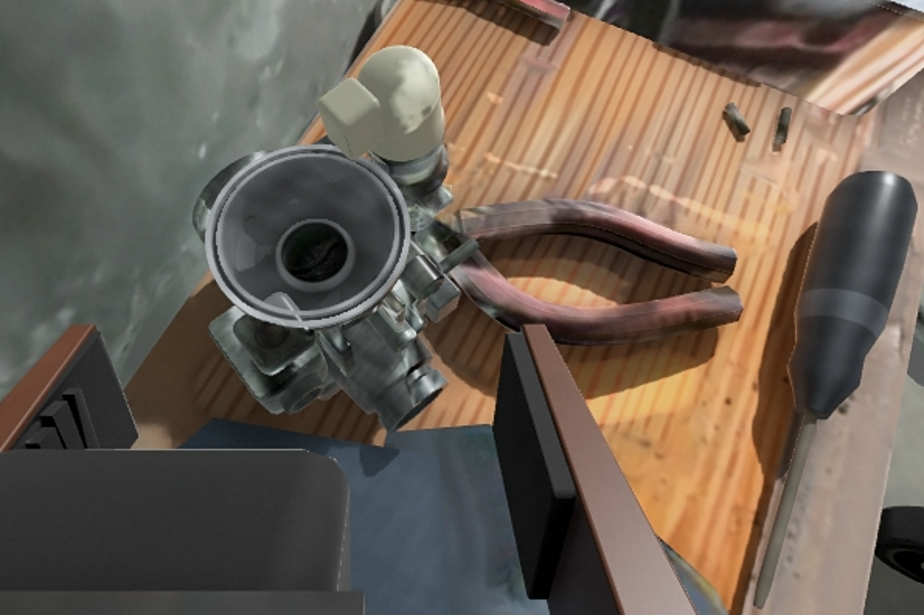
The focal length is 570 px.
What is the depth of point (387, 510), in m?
0.167
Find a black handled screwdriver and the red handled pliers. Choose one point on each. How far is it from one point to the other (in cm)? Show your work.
Black handled screwdriver: at (875, 238), depth ≈ 19.4 cm
Red handled pliers: at (496, 225), depth ≈ 21.1 cm
Offset across the image ≈ 12.6 cm
Depth offset = 21.1 − 19.4 = 1.7 cm
Total distance = √(offset across the image² + depth offset²) = √(12.6² + 1.7²) = 12.7 cm
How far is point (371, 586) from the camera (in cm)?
15.9
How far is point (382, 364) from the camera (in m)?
0.164
